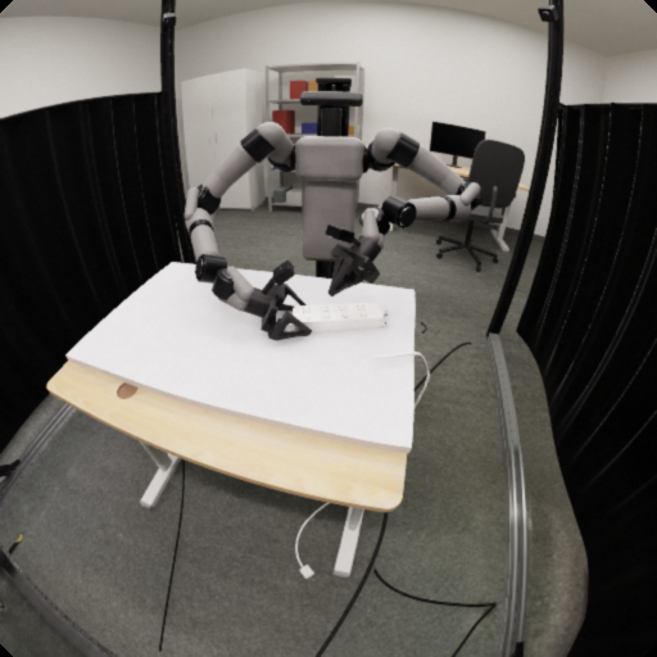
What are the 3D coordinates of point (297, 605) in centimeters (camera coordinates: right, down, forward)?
(-9.4, 82.8, 68.0)

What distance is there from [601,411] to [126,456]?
6.064ft

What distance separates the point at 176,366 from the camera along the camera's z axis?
586mm

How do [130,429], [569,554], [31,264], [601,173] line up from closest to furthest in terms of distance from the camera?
[130,429], [569,554], [601,173], [31,264]

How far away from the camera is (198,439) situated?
1.562ft

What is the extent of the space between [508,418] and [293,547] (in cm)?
101.4

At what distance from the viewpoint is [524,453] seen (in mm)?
1095

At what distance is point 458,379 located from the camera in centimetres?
146.2

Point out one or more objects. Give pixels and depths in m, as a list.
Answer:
- white power strip (311, 315): 0.690 m

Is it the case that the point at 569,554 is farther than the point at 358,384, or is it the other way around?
the point at 569,554

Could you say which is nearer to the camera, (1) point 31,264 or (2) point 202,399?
(2) point 202,399

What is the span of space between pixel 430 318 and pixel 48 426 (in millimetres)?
2202

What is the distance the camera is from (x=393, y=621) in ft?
2.07

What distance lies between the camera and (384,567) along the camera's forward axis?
78.2cm

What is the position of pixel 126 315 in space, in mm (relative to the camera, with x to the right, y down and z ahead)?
(-546, -36, 727)

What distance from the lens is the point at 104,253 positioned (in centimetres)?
138.8

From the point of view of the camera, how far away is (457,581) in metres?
0.72

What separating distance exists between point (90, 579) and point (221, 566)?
0.51 metres
